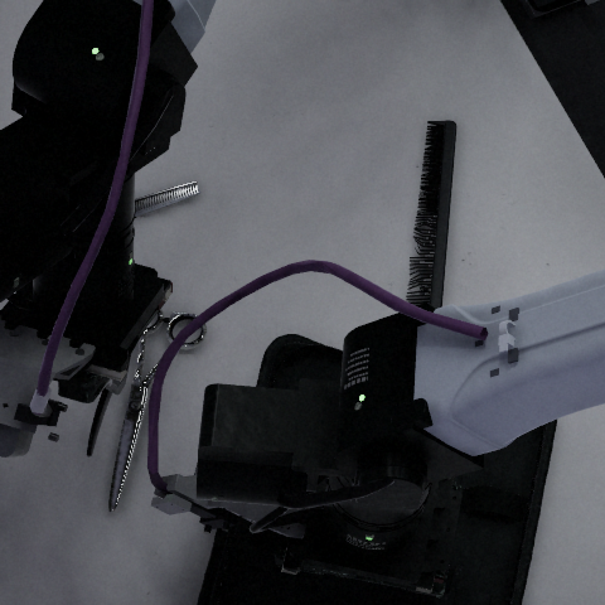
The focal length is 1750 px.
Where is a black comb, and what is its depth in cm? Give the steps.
Pixel: (434, 161)
Opposite edges: (417, 211), (449, 214)
Size in the image = sqrt((449 - 417)**2 + (214 - 211)**2) = 32 px
Physical size ~ 2.4 cm
Depth = focal length * physical size / size in the image = 1750 * 2.4 / 32 = 131.2 cm
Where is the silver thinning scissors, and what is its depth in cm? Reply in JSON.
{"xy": [159, 202], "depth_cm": 124.3}
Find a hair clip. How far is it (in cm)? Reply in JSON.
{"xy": [90, 451], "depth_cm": 108.3}
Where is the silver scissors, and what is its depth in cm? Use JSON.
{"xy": [126, 450], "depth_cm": 115.2}
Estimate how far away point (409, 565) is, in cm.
100.4
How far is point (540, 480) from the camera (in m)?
1.136
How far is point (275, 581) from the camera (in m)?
1.085
